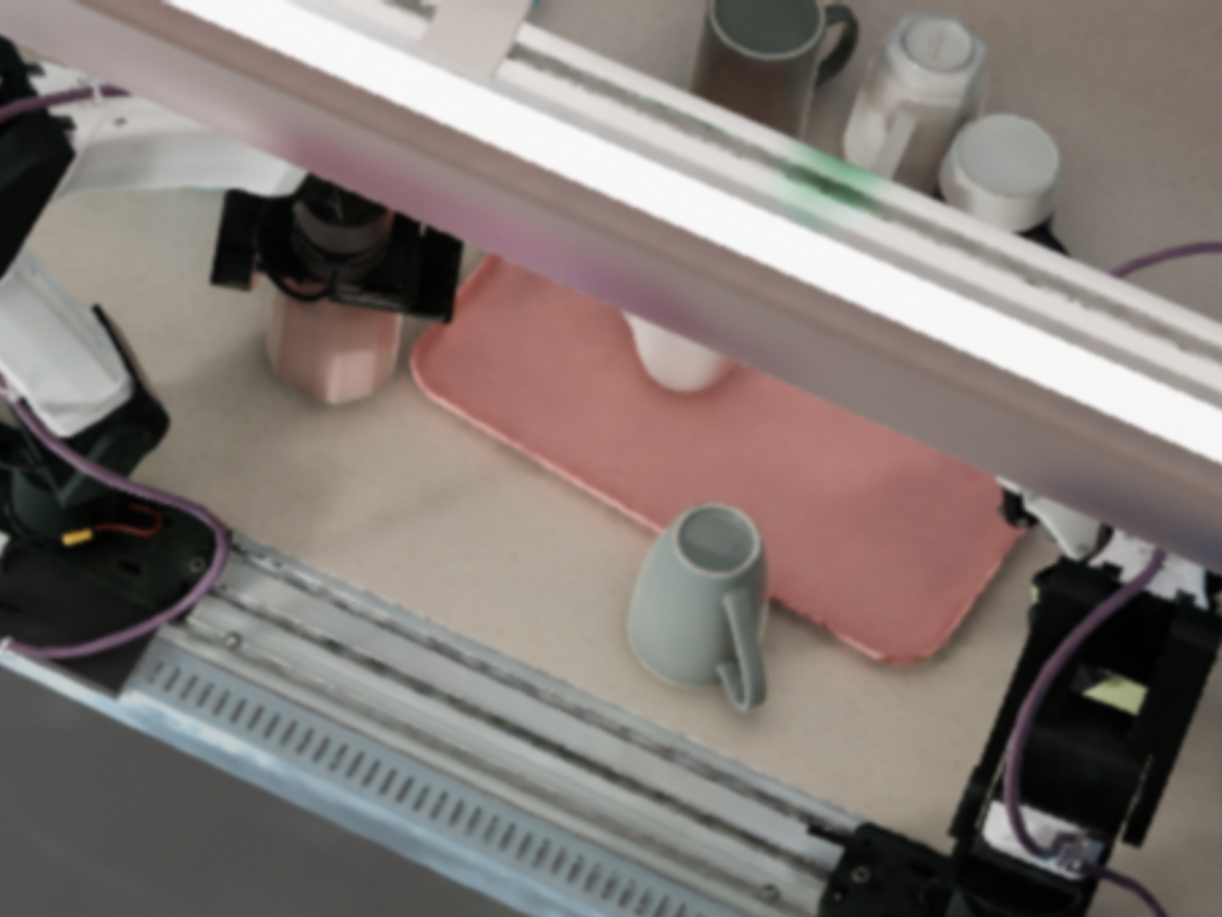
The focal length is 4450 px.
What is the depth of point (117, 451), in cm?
257.5
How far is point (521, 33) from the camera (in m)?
1.70
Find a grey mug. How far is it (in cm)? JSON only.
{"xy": [713, 605], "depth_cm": 258.9}
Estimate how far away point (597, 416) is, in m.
2.75
